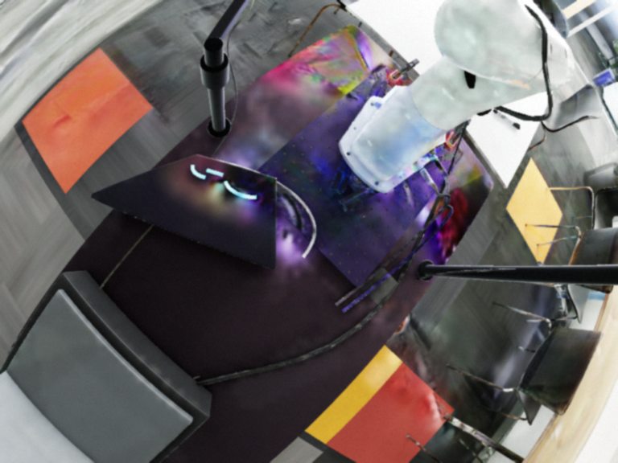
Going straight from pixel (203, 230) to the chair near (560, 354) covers sixty-two inches.
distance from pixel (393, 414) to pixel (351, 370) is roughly forty-six inches
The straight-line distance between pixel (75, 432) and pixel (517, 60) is thirty-four inches.
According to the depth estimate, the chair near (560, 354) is thirty-nine inches from the camera.
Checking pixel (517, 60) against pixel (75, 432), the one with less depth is pixel (517, 60).
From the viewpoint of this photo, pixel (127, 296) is nineteen inches away.
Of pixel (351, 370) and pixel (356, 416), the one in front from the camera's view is pixel (351, 370).
